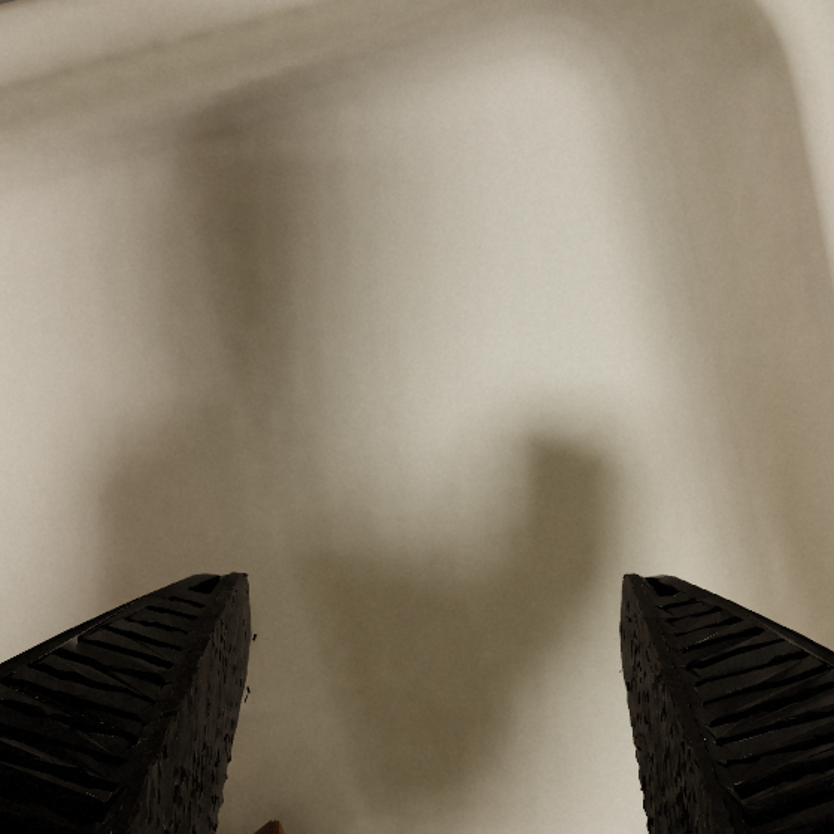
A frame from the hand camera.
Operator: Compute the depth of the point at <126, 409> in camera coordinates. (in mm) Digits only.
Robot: 274
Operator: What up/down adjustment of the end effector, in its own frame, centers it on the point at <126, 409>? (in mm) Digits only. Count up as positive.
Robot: -29
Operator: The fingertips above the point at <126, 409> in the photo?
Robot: no
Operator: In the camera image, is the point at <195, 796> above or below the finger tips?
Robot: below
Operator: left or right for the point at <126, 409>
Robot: left
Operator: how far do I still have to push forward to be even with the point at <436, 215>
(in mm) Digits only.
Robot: 114
